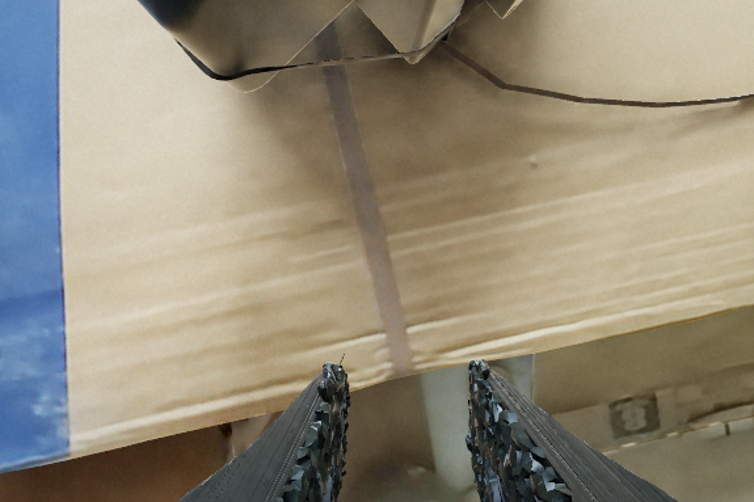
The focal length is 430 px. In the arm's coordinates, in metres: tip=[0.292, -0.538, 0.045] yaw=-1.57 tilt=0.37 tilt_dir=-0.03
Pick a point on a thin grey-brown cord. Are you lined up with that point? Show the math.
Thin grey-brown cord: pixel (443, 47)
Spot straight below the gripper: (395, 313)
Gap right in the picture ≈ 0.018 m
Gap up in the picture ≈ 0.103 m
Picture right, in the arm's axes = (cos(yaw), sin(yaw)) = (cos(-1.57), sin(-1.57)) = (0.001, -1.000)
Picture up, in the arm's axes = (-sin(yaw), cos(yaw)) = (1.000, 0.001)
Move = gap right × picture right + gap up × picture up = 0.018 × (0.001, -1.000) + 0.103 × (1.000, 0.001) = (0.103, -0.018) m
New position = tip + move = (0.292, -0.538) + (0.103, -0.018) = (0.395, -0.556) m
Length of the move = √(0.103² + (-0.018)²) = 0.105 m
Lined up (within 0.02 m)? 0.105 ≥ 0.02, so no
